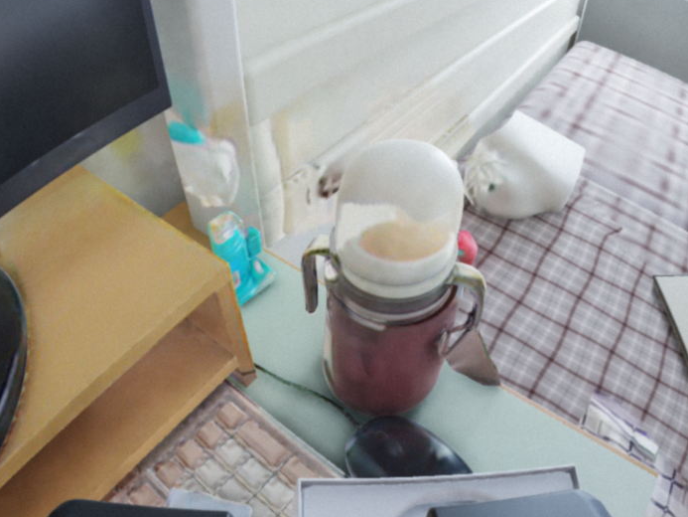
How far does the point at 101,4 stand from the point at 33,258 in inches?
6.41

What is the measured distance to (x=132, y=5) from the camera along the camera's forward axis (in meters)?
0.226

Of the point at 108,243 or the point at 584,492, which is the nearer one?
the point at 584,492

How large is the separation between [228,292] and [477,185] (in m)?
0.590

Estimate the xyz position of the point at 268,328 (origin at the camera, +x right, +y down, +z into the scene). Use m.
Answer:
(-0.060, 0.056, 0.393)

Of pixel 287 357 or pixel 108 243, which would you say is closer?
pixel 108 243

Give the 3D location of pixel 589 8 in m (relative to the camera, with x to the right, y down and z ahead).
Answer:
(0.879, -0.898, 1.494)

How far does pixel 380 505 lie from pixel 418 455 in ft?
0.493

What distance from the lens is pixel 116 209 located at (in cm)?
30.6

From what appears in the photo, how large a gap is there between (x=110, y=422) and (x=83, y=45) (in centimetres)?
22.6

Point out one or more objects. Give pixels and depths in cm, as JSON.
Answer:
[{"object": "white tufted rounded form", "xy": [547, 174], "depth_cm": 74.4}, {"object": "bottle", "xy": [359, 337], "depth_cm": 27.8}]

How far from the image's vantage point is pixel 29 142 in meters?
0.213

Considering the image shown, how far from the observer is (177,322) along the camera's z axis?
0.256 metres

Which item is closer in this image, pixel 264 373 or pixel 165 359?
pixel 165 359

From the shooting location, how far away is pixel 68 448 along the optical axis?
270 millimetres

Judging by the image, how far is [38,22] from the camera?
0.187 meters

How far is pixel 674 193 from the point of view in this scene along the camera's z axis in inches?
34.21

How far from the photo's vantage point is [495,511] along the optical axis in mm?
44
